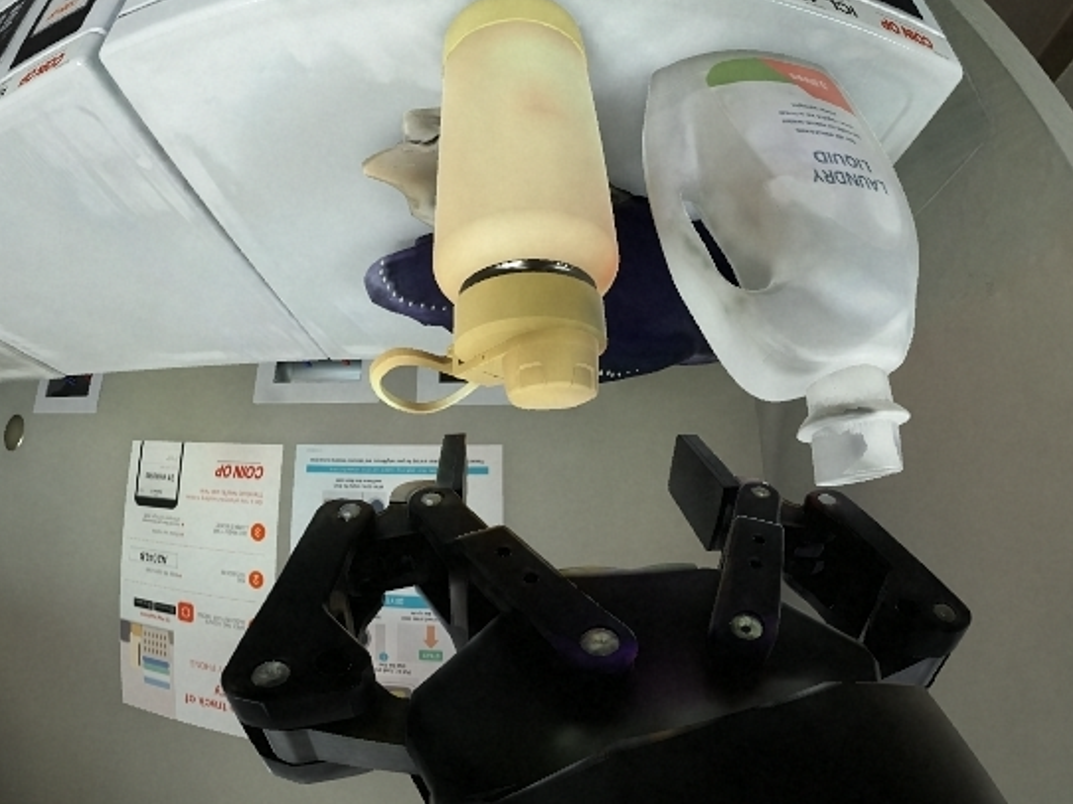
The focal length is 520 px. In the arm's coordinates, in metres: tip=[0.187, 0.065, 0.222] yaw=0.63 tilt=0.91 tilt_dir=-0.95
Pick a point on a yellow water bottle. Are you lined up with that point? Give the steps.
Yellow water bottle: pixel (544, 202)
Going straight down, the gripper lands at: (537, 22)
Gap right in the image ≈ -0.004 m
Gap up in the image ≈ -0.003 m
Image right, in the arm's axes = (cos(yaw), sin(yaw)) = (cos(0.63), sin(0.63)) = (0.808, 0.589)
Image up, in the arm's axes = (-sin(yaw), cos(yaw)) = (-0.589, 0.808)
Move = gap right · image right + gap up · image up = -0.004 · (0.808, 0.589) + (-0.003) · (-0.589, 0.808) = (-0.001, -0.005) m
Target = tip + move = (0.187, 0.065) + (-0.001, -0.005) = (0.186, 0.060) m
Distance to move = √((-0.001)² + (-0.005)²) = 0.005 m
Lined up (within 0.02 m)? 0.005 < 0.02, so yes
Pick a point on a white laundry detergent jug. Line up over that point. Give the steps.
White laundry detergent jug: pixel (763, 119)
Going straight down, the gripper lands at: (537, 22)
Gap right in the image ≈ 0.146 m
Gap up in the image ≈ -0.024 m
Image right, in the arm's axes = (cos(yaw), sin(yaw)) = (cos(0.63), sin(0.63)) = (0.808, 0.589)
Image up, in the arm's axes = (-sin(yaw), cos(yaw)) = (-0.589, 0.808)
Move = gap right · image right + gap up · image up = 0.146 · (0.808, 0.589) + (-0.024) · (-0.589, 0.808) = (0.132, 0.067) m
Target = tip + move = (0.187, 0.065) + (0.132, 0.067) = (0.319, 0.132) m
Distance to move = √(0.132² + 0.067²) = 0.148 m
Lined up before moving (within 0.02 m)? 0.148 ≥ 0.02, so no
